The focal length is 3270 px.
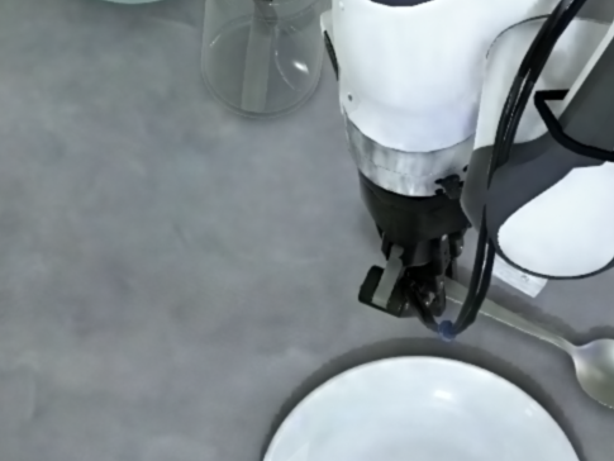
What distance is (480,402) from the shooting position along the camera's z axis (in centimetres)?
194.0

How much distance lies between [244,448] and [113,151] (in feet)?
0.70

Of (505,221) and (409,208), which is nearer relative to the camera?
(505,221)

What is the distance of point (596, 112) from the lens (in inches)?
62.38

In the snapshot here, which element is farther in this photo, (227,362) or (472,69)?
(227,362)

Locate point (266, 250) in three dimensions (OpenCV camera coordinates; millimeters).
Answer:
(-25, 12, 1994)

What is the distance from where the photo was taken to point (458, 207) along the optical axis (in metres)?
1.83

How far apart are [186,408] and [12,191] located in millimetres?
178

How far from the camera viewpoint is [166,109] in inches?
80.02

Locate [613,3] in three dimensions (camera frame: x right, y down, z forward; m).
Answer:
(0.158, -0.117, 1.684)

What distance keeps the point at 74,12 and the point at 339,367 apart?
29.3 centimetres

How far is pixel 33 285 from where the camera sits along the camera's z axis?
6.471 feet

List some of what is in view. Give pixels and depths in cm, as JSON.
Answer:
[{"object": "utensil", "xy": [604, 375], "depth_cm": 196.2}]

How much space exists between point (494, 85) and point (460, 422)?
318mm

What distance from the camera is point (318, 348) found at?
6.453 feet

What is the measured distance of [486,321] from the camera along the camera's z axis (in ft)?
6.50

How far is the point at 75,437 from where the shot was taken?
6.333ft

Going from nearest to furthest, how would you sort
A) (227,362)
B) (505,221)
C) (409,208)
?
(505,221) < (409,208) < (227,362)
